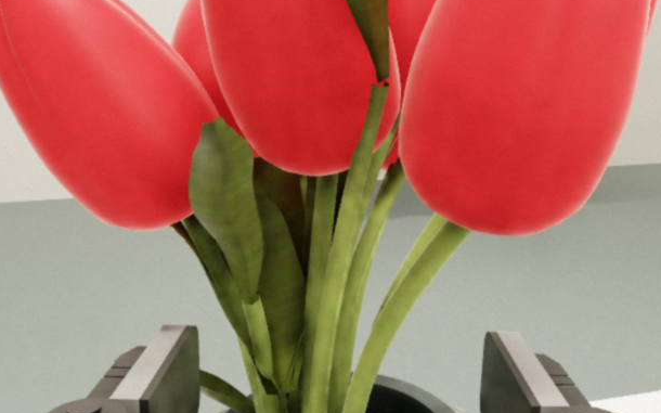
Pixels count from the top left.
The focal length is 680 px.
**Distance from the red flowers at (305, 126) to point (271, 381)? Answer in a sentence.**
The segment joining point (271, 381) and the red flowers at (305, 126) has a length of 0.060 m.

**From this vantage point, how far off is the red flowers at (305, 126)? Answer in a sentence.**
Seen from the camera, the red flowers at (305, 126) lies at a depth of 0.117 m.

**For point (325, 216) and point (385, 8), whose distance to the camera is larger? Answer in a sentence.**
Of point (325, 216) and point (385, 8), the one farther from the camera is point (325, 216).

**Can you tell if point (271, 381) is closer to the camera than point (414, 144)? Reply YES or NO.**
NO

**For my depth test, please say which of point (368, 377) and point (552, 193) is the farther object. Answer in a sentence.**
Comparing point (368, 377) with point (552, 193), the object at greater depth is point (368, 377).

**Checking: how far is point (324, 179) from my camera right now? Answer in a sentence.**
The range from the camera to point (324, 179) is 0.139 m.

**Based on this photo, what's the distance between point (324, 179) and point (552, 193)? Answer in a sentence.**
A string stretched from point (324, 179) to point (552, 193) would measure 0.055 m.

